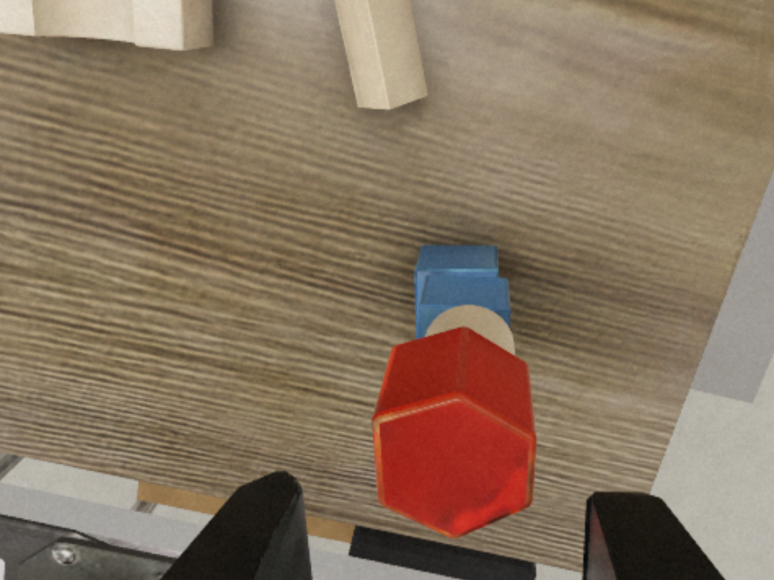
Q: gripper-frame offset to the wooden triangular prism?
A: 3.3 cm to the left, then 7.5 cm up, then 15.1 cm forward
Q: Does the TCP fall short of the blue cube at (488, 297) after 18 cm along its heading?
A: no
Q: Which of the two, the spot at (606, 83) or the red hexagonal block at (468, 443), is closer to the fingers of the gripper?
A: the red hexagonal block at (468, 443)
